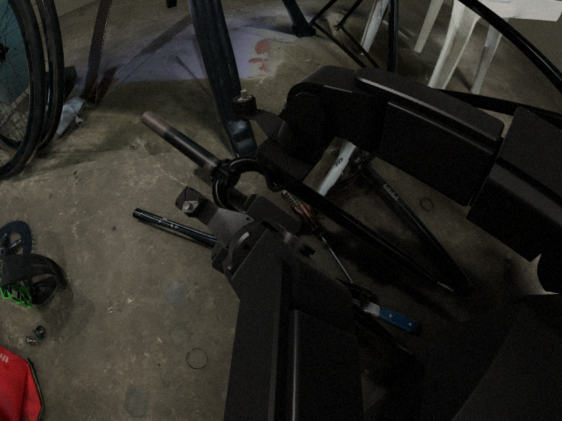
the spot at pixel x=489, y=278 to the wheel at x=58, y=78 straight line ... 105.5 centimetres
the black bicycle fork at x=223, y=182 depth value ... 43.5 centimetres
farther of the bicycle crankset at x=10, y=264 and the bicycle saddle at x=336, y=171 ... the bicycle saddle
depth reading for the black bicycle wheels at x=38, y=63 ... 39.9 centimetres
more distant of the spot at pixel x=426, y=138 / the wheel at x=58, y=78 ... the wheel at x=58, y=78
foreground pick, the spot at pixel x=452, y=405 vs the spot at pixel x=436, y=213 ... the spot at pixel x=452, y=405
